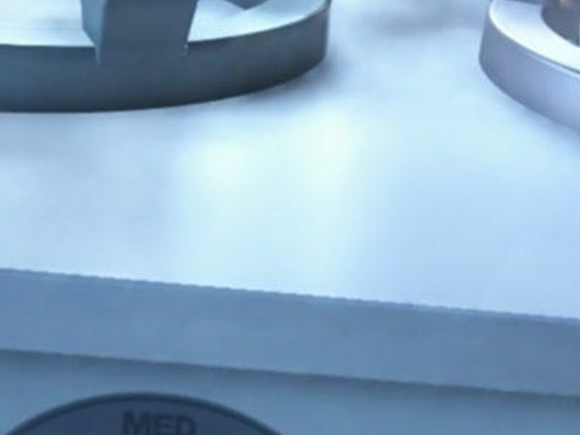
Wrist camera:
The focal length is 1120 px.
what is the distance from camera to the surface at (450, 171) minus the distance to the surface at (3, 412)
Roughly is fine. Say it as you would aloud.
one inch
How far does the camera sit from the surface at (34, 84)? Roughly is fine. Say it as you would aloud.
eight inches
How much further from the camera does the surface at (135, 10) appear to be than the surface at (55, 274)? Roughly is fine. Say it as you would aloud.
two inches
Say the depth of the surface at (506, 77). Roughly is fine. Say it as you would aloud.
nine inches
How much distance separates the camera from the surface at (257, 80)? Roughly is fine. Say it as you would aloud.
nine inches
Next, the distance between the surface at (34, 84) and the surface at (450, 171). Roughly is fine. Say it as you would aloud.
three inches
Using depth, how far is the surface at (257, 80) from the surface at (3, 412)? Roughly is fine. Say it as you would aloud.
three inches
